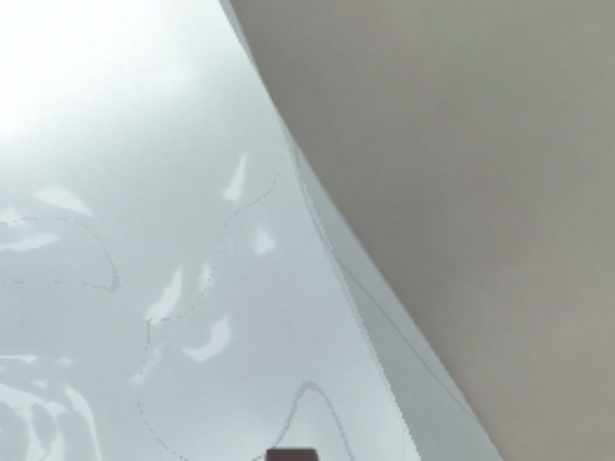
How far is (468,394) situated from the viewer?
141 millimetres

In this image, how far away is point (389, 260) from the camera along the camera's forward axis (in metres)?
0.14

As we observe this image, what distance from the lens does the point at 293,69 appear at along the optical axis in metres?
0.13

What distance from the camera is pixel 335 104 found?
0.423 feet

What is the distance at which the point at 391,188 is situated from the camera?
133mm

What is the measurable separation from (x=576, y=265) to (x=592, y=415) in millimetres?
17

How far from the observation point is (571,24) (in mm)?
128

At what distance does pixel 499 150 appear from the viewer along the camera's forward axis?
132mm

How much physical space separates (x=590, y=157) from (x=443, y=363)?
2.6 cm

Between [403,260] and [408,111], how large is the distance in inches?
0.61

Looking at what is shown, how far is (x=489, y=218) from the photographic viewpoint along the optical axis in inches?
5.29

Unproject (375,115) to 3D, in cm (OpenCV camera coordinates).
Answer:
(0.6, -1.1, 13.0)

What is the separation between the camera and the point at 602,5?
0.417ft

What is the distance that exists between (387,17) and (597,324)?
0.04 meters

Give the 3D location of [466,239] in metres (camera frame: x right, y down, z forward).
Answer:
(0.016, 0.001, 0.135)

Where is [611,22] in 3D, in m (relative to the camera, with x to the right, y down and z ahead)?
(0.028, -0.019, 0.128)
